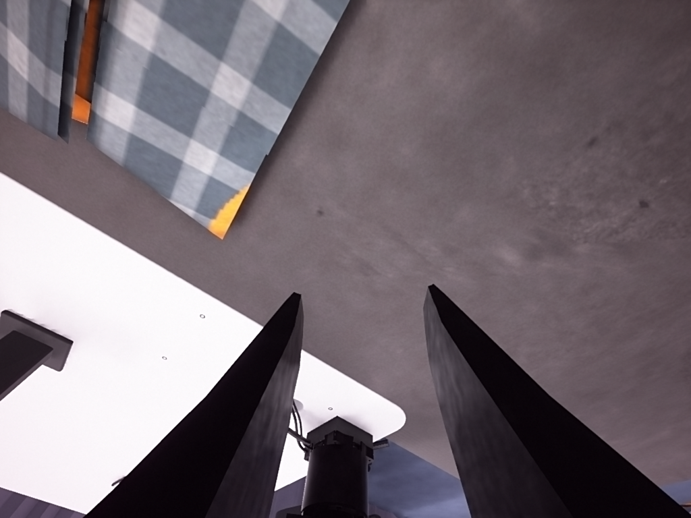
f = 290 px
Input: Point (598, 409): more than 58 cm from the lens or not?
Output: no
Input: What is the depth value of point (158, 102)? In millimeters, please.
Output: 136 mm
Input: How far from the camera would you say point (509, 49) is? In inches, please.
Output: 5.2 in
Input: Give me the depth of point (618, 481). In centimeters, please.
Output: 4.2 cm
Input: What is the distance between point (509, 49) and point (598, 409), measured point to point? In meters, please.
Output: 0.309 m
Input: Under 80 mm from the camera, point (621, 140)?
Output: no
